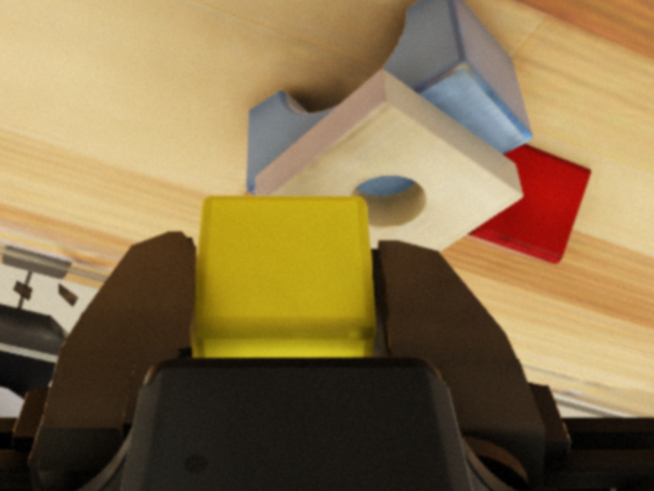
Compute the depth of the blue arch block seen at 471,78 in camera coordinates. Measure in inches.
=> about 7.4in
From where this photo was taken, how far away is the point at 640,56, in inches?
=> about 8.7in
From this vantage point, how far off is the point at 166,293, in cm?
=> about 13.2cm
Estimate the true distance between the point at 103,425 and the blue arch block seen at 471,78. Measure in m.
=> about 0.113m
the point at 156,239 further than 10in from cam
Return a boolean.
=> false
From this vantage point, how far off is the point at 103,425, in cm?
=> about 10.7cm
